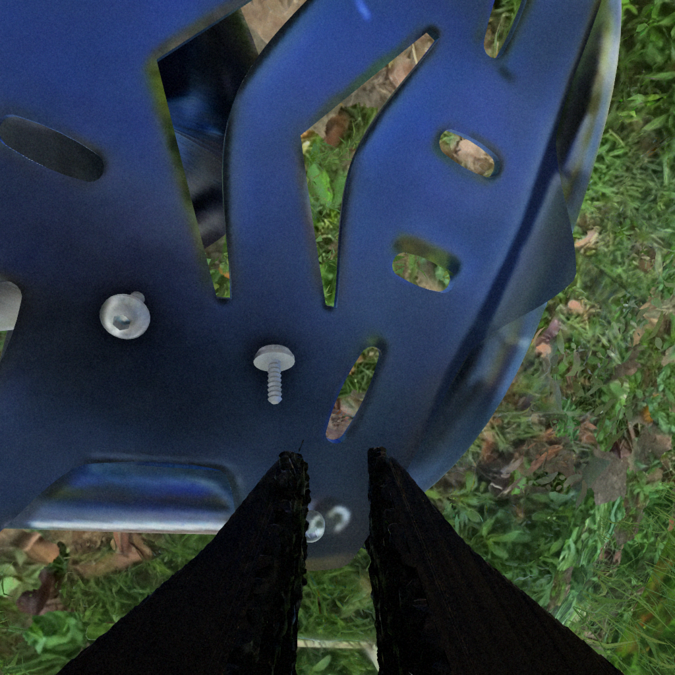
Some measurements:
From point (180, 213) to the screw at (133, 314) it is 31 mm.
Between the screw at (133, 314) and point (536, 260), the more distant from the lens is point (536, 260).
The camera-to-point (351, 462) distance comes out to 169 mm.
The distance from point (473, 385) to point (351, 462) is 48 mm.
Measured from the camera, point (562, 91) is 165 mm away.
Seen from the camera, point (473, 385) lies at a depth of 178 mm.
